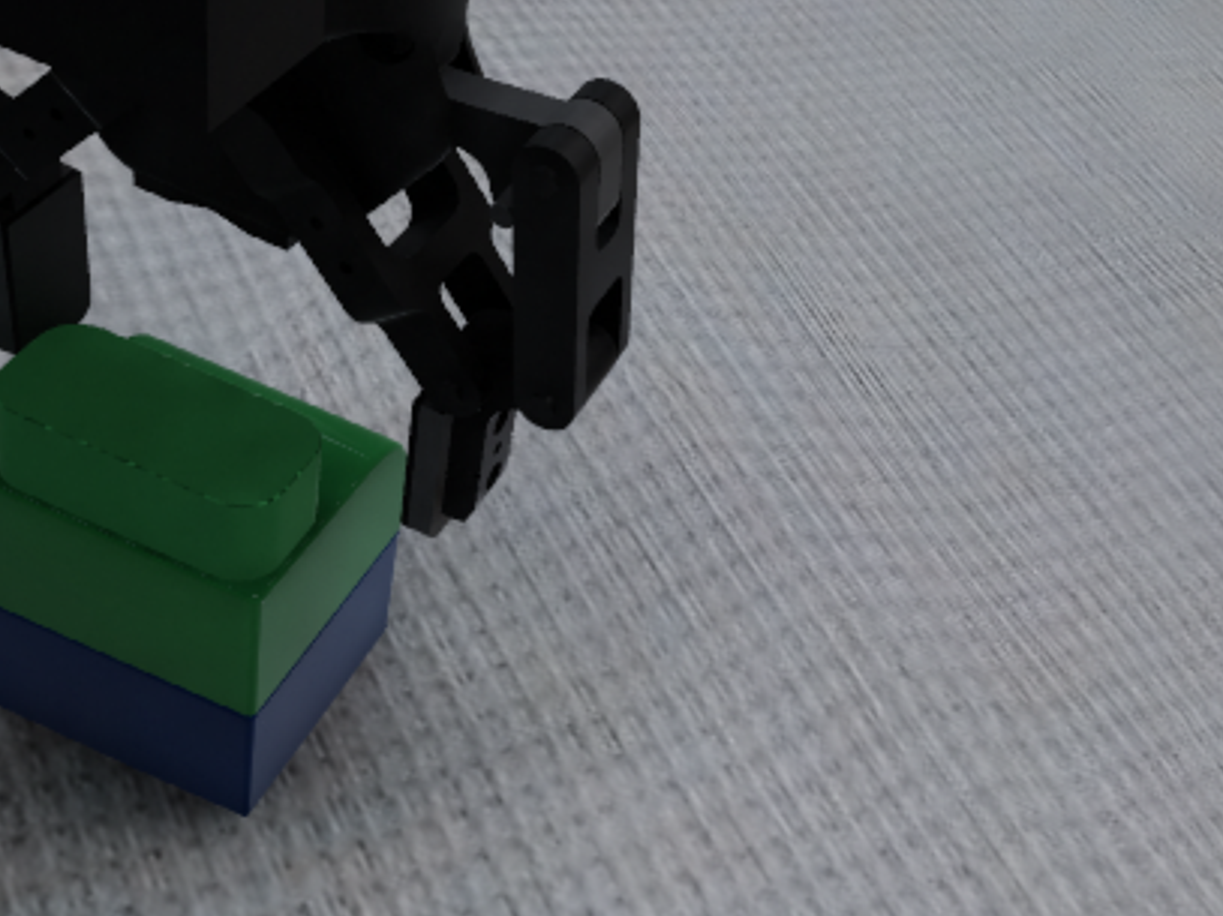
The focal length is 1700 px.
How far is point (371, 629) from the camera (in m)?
0.408
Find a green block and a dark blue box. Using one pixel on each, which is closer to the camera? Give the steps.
Green block: pixel (145, 566), depth: about 32.9 cm
Dark blue box: pixel (109, 722), depth: about 36.7 cm
Depths: 32.9 < 36.7
Answer: green block
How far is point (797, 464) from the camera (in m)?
0.503
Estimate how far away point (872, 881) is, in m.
0.406
